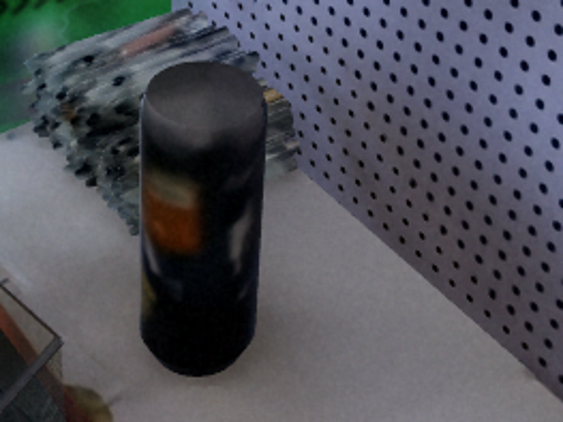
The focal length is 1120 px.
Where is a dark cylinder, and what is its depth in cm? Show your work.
Location: (212, 200)
Opposite edges: (139, 215), (261, 215)
Apparent span = 261 - 139 = 122 px
Real span ≈ 6.6 cm
Distance = focal length · real span / apparent span = 1120 · 6.6 / 122 = 60.6 cm
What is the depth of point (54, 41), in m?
0.823
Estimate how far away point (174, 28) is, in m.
0.837
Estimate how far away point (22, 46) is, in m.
0.803
